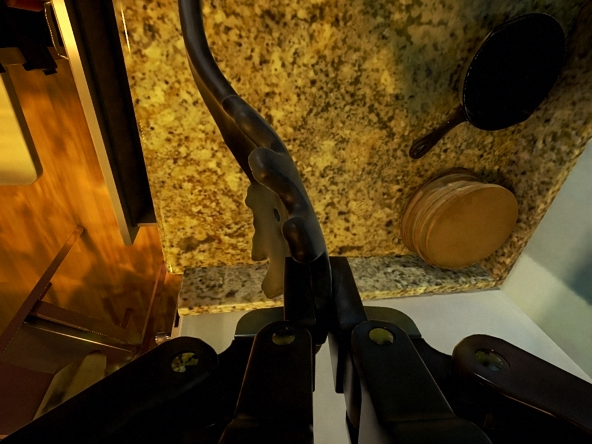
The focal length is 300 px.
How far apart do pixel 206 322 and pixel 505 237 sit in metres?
0.560

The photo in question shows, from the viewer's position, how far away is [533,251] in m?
0.549

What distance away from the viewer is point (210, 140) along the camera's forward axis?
447 millimetres

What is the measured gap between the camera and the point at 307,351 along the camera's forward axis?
2.24 inches

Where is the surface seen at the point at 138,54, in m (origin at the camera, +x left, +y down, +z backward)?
(0.195, -0.208, -0.373)

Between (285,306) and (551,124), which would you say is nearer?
(285,306)

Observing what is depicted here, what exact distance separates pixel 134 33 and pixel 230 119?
1.176 feet

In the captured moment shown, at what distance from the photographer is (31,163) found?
44.2 centimetres

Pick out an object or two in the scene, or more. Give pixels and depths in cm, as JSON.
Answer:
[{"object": "black cast iron skillet", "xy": [495, 74], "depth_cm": 46.8}, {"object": "dark spaghetti fork", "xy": [271, 200], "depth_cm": 12.7}]

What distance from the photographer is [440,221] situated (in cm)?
51.1

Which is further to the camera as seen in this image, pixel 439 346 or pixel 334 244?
pixel 334 244

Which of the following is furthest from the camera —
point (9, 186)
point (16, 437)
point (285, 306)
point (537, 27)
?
point (9, 186)

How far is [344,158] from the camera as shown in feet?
1.652

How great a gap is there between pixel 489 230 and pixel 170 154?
0.559m

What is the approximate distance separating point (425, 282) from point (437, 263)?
1.77 inches

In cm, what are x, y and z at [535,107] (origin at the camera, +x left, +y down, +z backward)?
(-38.1, -18.3, -48.1)

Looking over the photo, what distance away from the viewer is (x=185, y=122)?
1.400 feet

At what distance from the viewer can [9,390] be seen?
0.854 meters
